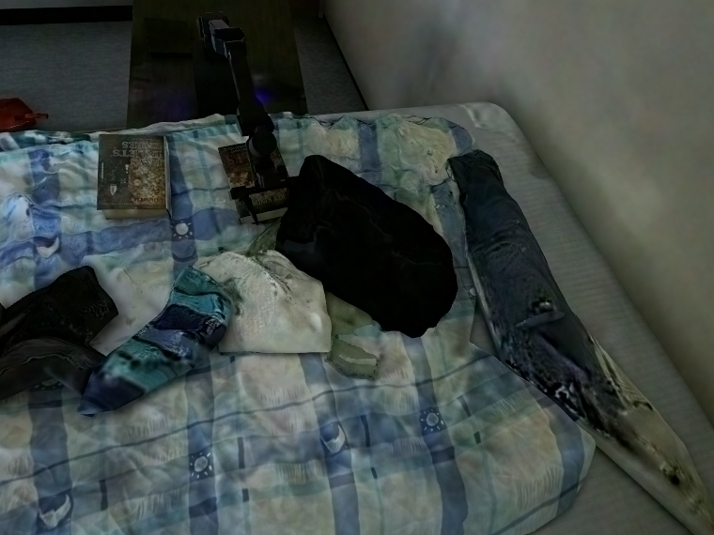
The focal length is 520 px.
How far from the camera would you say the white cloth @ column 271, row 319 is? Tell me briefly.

That's 1.13 m.

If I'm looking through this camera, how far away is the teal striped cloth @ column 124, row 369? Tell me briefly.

Estimated at 1.00 m.

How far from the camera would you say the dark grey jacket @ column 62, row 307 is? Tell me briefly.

1.11 m, roughly.

